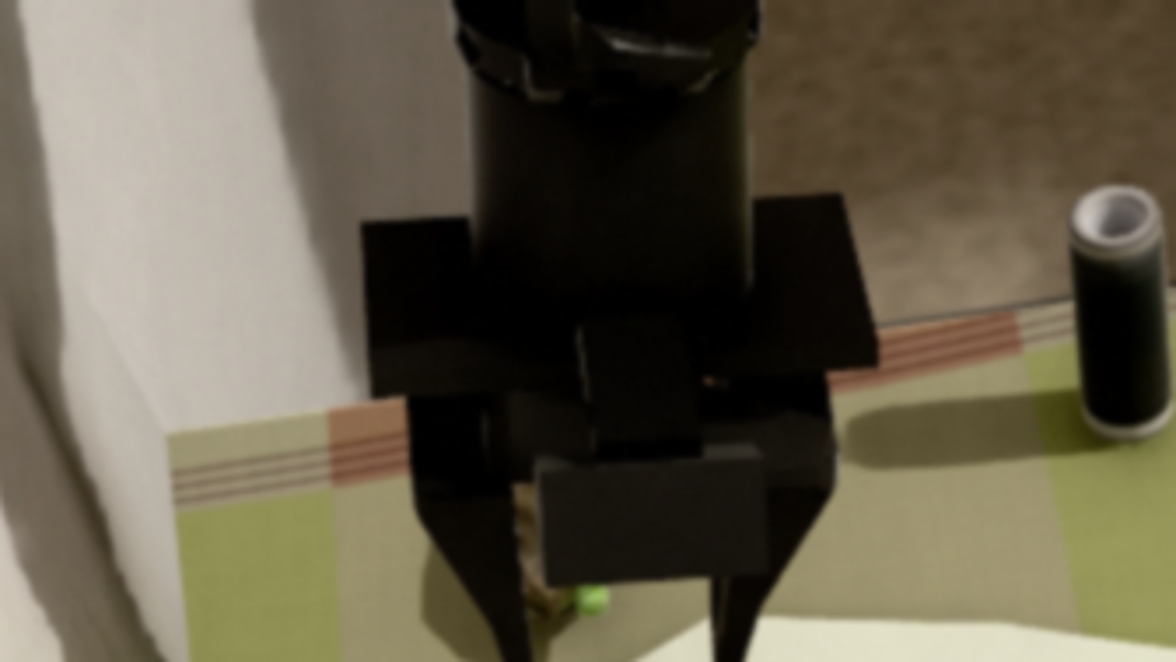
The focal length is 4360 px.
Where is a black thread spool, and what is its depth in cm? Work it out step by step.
Position in the image: (1128, 320)
Edges: (1075, 318), (1168, 311)
Span in pixels = √((1168 - 1075)² + (318 - 311)²) = 93 px
Real span ≈ 2.2 cm
Distance = focal length · real span / span in pixels = 4360 · 2.2 / 93 = 103.1 cm
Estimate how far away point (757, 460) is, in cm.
81.0
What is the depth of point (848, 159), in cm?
221.9
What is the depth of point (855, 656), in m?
1.014
